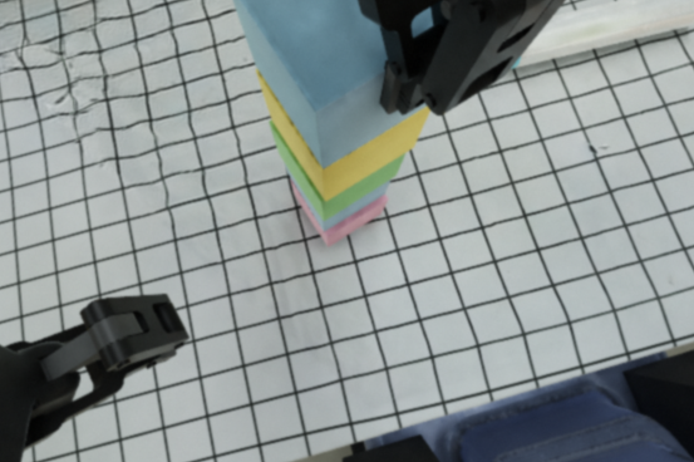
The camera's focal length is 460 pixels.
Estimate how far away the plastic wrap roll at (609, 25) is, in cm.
50.6
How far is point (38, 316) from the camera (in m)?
0.522
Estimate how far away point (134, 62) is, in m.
0.585
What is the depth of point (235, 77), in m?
0.571
